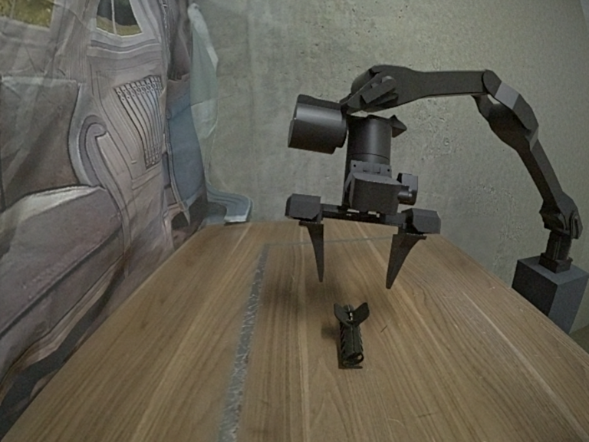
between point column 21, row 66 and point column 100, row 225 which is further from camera point column 100, row 225
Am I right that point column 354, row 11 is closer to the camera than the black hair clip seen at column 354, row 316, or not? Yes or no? no
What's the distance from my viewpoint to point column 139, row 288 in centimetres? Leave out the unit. 52
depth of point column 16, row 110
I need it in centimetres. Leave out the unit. 20
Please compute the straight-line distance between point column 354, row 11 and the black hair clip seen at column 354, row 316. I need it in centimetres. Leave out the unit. 93
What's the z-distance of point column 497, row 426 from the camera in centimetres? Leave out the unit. 18
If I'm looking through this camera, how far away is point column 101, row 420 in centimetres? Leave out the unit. 21
